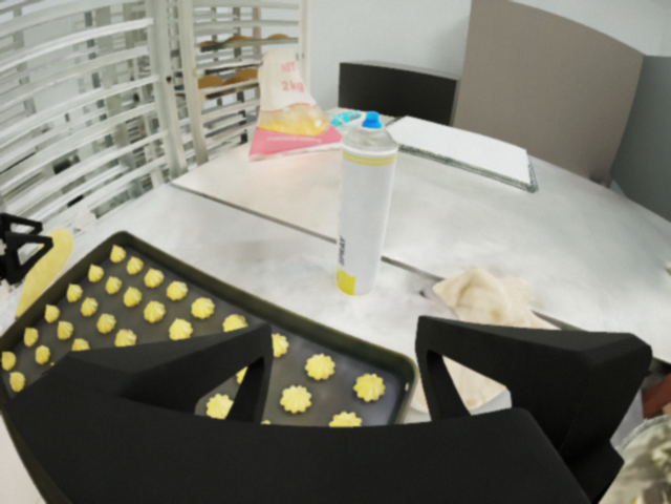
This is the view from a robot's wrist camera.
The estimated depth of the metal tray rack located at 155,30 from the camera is 51.8cm.
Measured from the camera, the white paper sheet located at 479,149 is 94.8cm away.
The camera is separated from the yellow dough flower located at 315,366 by 32.8cm.
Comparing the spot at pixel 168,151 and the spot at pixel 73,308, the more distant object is the spot at pixel 168,151.
